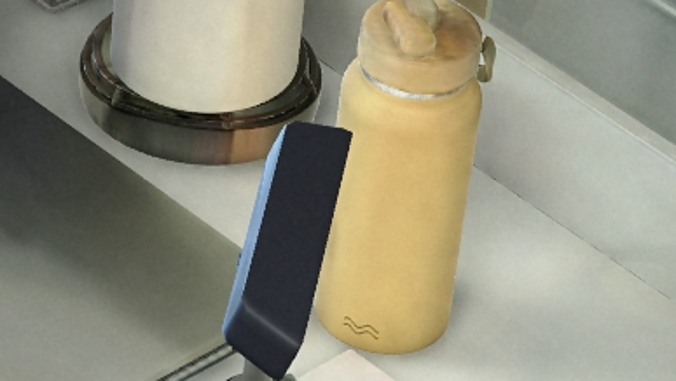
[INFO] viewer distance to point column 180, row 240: 286 centimetres
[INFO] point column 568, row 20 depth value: 289 centimetres
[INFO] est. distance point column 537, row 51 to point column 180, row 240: 28 centimetres
